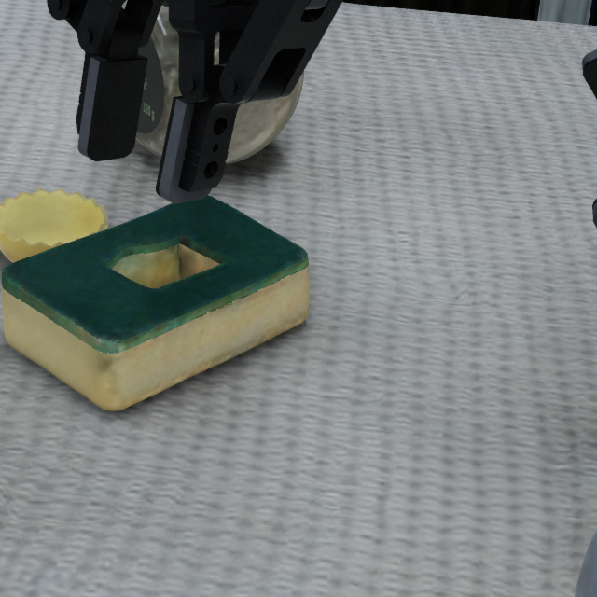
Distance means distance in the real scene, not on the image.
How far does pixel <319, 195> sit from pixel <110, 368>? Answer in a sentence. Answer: The real-world distance between pixel <110, 368> and pixel <319, 195> is approximately 20.2cm.
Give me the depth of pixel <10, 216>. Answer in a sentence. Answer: Along the camera's viewing axis, pixel <10, 216> is 68.5cm out.
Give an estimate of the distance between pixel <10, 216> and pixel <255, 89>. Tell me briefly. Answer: Straight-line distance, pixel <10, 216> to pixel <255, 89>: 19.7cm.
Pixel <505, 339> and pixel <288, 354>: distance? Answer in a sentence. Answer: The actual distance between pixel <505, 339> and pixel <288, 354> is close to 9.1cm.
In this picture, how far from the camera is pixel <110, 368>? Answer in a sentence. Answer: Pixel <110, 368> appears at a camera distance of 58.3cm.
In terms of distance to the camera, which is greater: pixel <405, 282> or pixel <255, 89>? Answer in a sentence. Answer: In this photo, of pixel <405, 282> and pixel <255, 89>, the more distant one is pixel <405, 282>.
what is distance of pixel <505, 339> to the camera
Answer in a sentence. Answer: Looking through the camera, pixel <505, 339> is about 66.0cm away.
